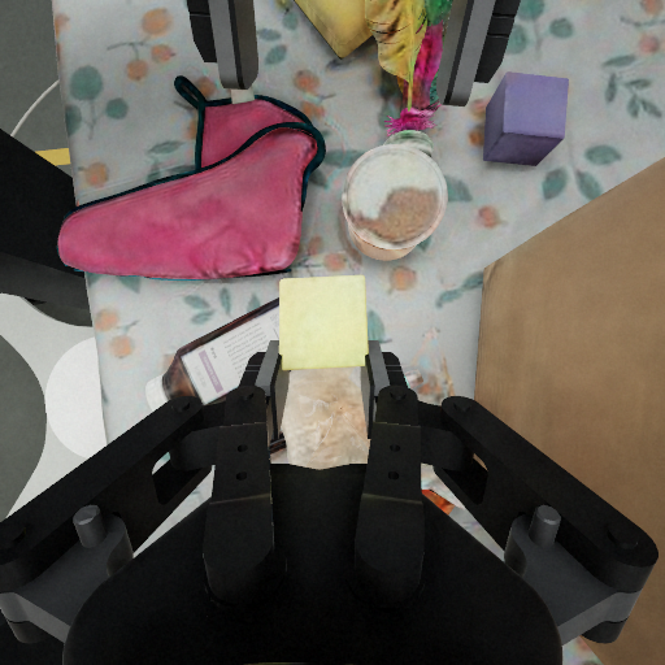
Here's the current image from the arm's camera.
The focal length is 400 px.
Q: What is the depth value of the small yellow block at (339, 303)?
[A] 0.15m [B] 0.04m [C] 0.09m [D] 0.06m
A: [A] 0.15m
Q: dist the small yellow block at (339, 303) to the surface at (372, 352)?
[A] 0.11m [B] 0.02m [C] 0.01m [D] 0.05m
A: [B] 0.02m
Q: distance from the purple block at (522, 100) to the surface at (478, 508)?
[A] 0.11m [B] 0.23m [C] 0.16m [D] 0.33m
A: [D] 0.33m
